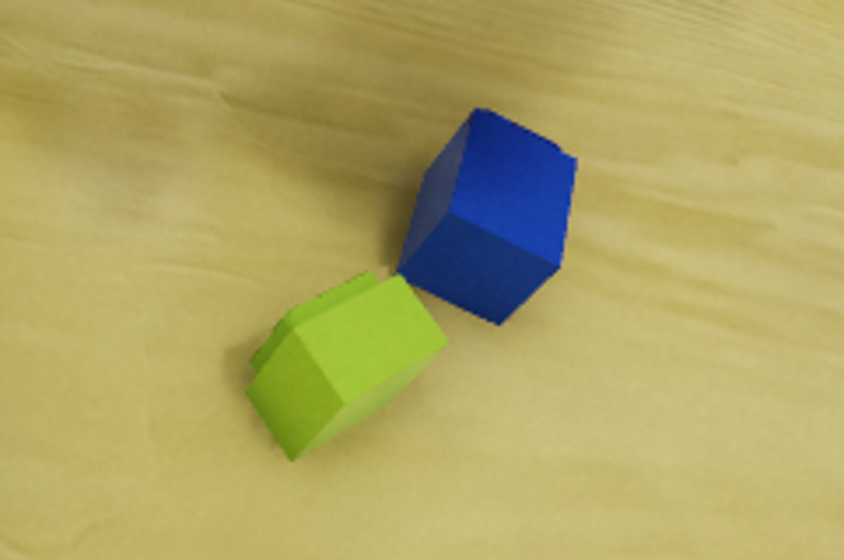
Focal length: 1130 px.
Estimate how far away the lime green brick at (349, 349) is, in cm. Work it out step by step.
Actual span ≈ 4.4 cm
Edge pixels: (256, 411), (420, 304)
Apparent span = √((420 − 256)² + (411 − 304)²) = 196 px
Depth = focal length × actual span / apparent span = 1130 × 4.4 / 196 = 25.4 cm
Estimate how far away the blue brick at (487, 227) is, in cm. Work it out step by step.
Actual span ≈ 5.1 cm
Edge pixels: (450, 303), (535, 133)
Apparent span = √((535 − 450)² + (303 − 133)²) = 190 px
Depth = focal length × actual span / apparent span = 1130 × 5.1 / 190 = 30.3 cm
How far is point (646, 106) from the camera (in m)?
0.387
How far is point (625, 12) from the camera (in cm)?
41.5
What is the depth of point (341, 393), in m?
0.231
